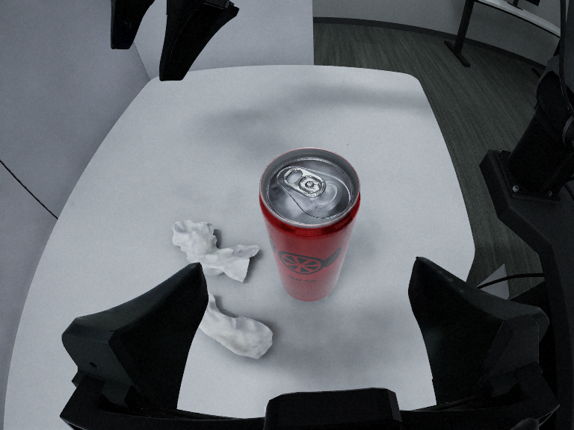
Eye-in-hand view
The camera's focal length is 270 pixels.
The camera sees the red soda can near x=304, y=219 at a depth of 5.3 inches.
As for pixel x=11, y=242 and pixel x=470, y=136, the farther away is pixel x=470, y=136.
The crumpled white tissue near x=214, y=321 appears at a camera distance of 8.6 inches.
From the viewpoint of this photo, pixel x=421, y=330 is 4.1 inches away.
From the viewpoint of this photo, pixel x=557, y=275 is 8.5 inches away.
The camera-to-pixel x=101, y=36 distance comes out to 13.9 inches.
